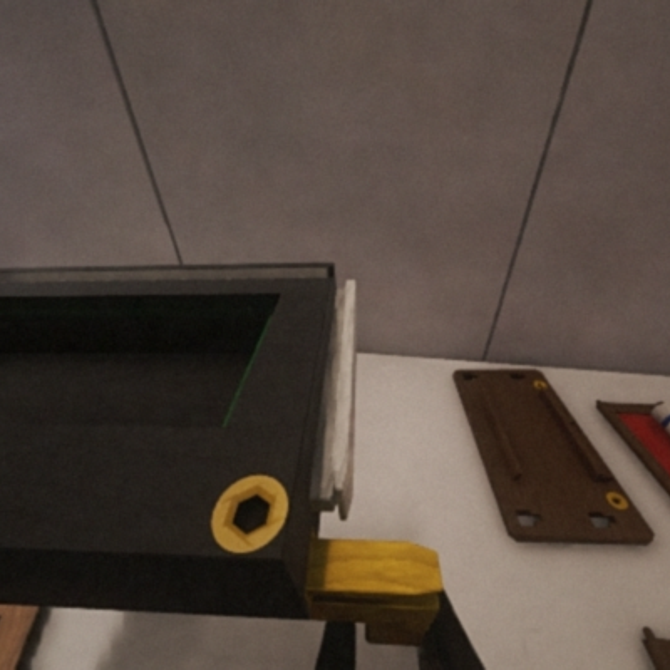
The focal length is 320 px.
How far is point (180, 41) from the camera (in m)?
0.29
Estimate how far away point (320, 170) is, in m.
0.33
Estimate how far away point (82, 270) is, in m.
0.13
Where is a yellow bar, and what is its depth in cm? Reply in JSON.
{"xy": [396, 568], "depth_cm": 6.3}
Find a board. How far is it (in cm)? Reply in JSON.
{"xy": [533, 478], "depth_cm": 28.1}
